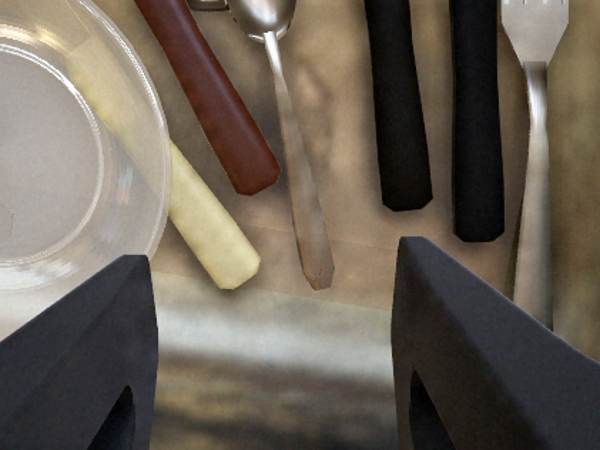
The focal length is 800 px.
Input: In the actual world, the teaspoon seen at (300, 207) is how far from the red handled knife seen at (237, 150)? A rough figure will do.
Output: 3 centimeters
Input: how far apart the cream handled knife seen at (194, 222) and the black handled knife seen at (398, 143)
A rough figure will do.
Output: 7 centimeters
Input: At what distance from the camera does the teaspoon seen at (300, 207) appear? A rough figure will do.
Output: 27 centimeters
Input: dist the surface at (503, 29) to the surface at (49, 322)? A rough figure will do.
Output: 23 centimeters
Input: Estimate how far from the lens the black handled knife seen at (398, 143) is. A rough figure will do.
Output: 26 centimeters
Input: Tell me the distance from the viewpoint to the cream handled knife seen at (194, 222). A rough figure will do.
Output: 26 centimeters
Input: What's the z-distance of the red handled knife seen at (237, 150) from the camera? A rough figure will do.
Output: 26 centimeters
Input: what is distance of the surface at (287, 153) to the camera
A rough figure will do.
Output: 27 centimeters
